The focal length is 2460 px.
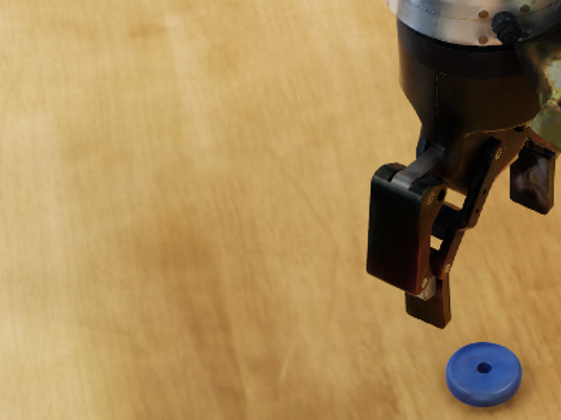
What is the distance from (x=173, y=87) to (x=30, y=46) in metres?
0.095

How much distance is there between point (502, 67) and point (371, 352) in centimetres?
25.5

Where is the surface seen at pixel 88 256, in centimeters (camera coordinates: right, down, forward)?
(-10.3, 2.5, 132.0)

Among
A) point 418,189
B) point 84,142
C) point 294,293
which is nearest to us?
point 418,189

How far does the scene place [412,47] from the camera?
3.478 ft

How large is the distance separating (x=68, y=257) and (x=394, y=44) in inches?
9.57

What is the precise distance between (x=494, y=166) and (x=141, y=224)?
0.288 meters

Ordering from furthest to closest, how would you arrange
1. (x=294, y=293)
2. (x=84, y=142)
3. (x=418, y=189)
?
(x=84, y=142)
(x=294, y=293)
(x=418, y=189)

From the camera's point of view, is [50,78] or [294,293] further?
[50,78]

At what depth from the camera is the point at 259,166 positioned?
1363 millimetres

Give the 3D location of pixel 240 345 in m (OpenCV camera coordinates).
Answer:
(-0.020, 0.070, 1.267)

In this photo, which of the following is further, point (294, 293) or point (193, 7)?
point (193, 7)

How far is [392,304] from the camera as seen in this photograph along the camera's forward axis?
1.282 m

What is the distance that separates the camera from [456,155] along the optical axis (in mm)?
1084

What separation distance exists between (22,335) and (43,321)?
14mm

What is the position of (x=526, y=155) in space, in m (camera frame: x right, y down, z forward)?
(0.118, -0.026, 1.180)

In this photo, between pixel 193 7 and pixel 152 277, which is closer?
pixel 152 277

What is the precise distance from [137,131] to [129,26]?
0.093 metres

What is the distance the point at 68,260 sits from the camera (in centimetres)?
131.8

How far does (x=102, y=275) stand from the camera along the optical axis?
4.293ft

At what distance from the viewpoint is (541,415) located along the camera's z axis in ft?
4.007

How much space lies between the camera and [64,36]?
1.453m

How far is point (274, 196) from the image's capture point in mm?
1345
